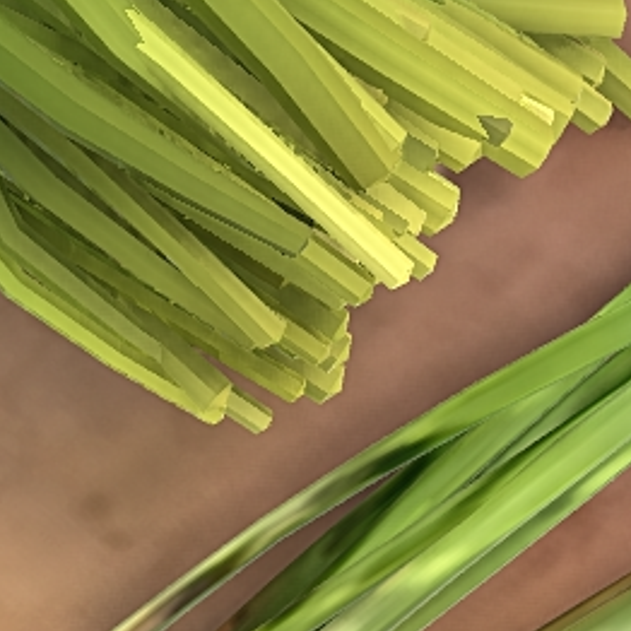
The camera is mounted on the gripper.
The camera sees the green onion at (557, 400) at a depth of 0.282m.
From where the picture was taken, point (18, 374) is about 0.299m away.
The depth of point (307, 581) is 0.292m.
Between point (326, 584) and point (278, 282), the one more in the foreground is point (278, 282).
